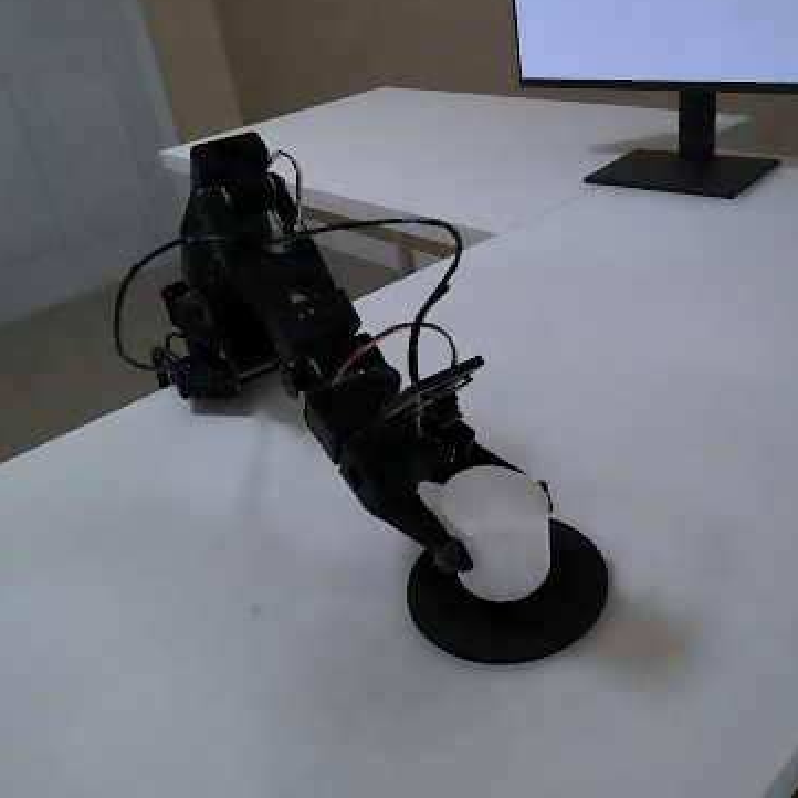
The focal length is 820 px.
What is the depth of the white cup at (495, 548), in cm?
47.1
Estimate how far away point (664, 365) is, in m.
0.70
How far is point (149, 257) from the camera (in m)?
0.51
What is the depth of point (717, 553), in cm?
49.7
